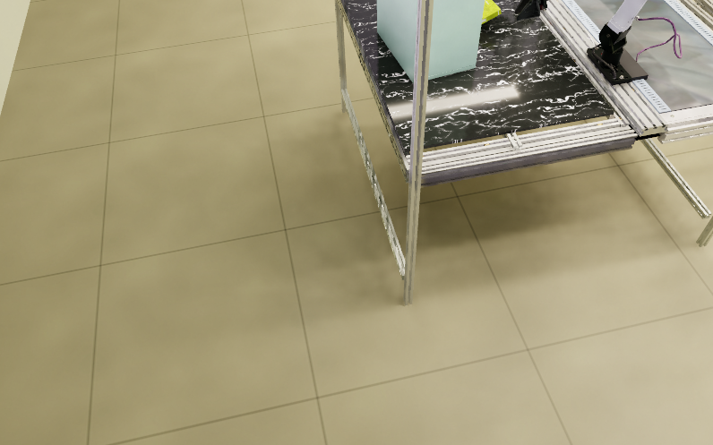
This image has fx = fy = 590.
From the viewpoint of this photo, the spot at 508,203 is 2.69 meters away.
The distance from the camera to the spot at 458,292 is 2.40 meters.
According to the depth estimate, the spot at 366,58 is 2.22 meters from the camera.
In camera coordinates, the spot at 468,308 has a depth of 2.35 meters.
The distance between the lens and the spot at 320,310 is 2.36 meters.
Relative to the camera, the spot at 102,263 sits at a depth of 2.55 meters.
